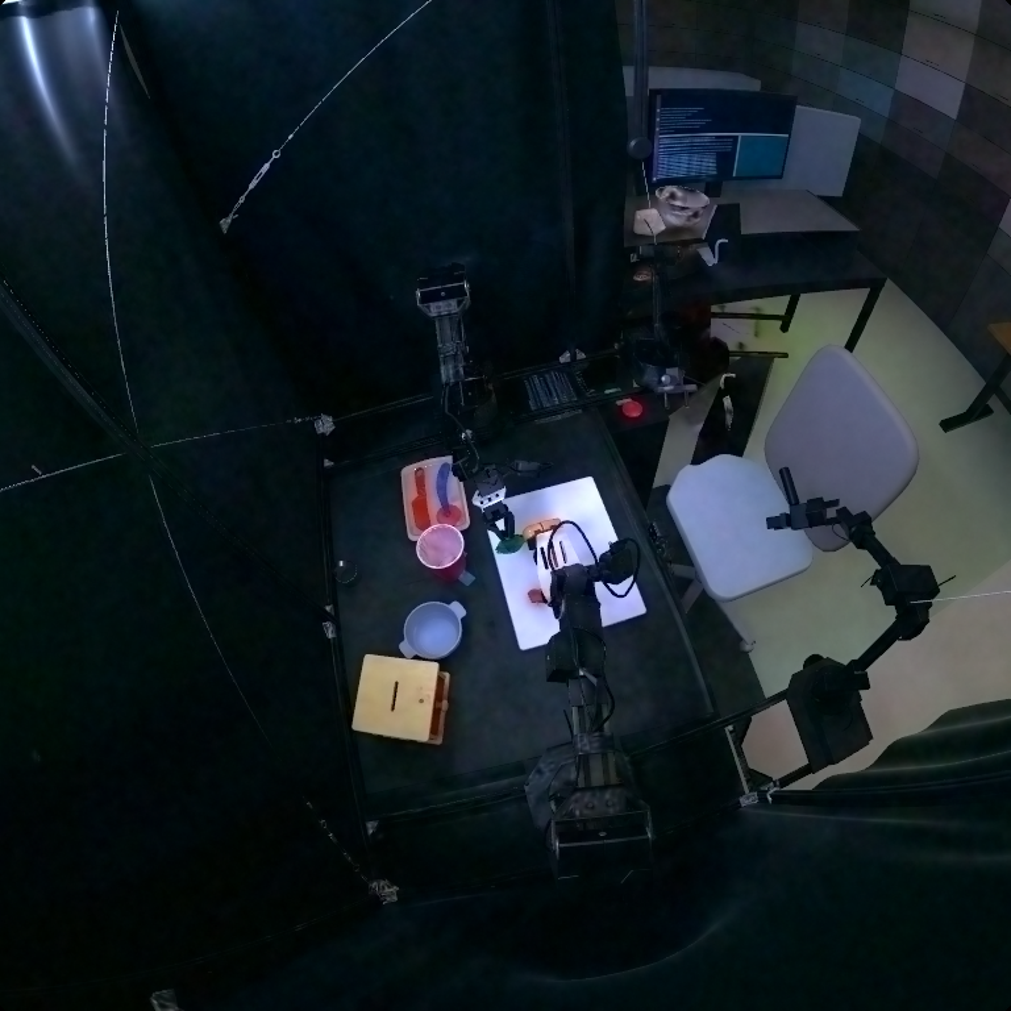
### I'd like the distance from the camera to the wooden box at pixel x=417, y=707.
The distance from the camera to the wooden box at pixel x=417, y=707 comes out to 82 cm.

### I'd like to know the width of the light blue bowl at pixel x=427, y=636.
The width across the light blue bowl at pixel x=427, y=636 works out to 12 cm.

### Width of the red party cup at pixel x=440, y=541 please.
For the red party cup at pixel x=440, y=541, the width is 11 cm.

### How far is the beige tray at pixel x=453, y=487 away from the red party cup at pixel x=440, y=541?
Measured in 3D, the distance from the beige tray at pixel x=453, y=487 to the red party cup at pixel x=440, y=541 is 18 cm.

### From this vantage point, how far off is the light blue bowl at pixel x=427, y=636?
The light blue bowl at pixel x=427, y=636 is at a depth of 100 cm.

